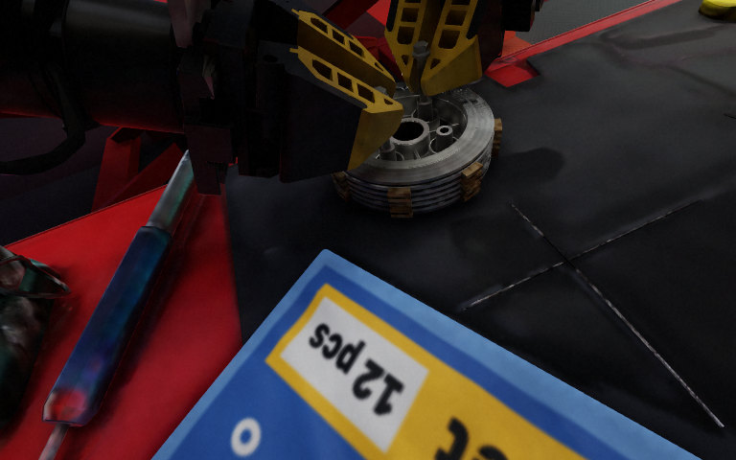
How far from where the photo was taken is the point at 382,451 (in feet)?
0.44

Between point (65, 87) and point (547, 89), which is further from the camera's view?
point (547, 89)

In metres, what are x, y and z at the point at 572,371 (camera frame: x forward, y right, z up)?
(0.146, 0.088, -0.061)

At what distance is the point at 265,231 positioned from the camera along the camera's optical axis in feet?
0.75

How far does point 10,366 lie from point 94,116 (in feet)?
0.48

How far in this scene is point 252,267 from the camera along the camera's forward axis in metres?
0.21

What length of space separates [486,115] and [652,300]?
0.13m

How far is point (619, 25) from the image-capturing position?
0.31m

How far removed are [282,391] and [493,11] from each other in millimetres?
234

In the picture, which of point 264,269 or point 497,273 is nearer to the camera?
point 497,273

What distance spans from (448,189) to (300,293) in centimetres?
10.3

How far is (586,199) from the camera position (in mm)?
200

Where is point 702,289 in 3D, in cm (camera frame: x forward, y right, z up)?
(15.8, 15.5, -2.8)

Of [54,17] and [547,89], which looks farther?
[547,89]

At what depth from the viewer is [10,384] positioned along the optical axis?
0.589ft

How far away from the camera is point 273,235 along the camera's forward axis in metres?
0.22

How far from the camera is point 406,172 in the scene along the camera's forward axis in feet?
0.63
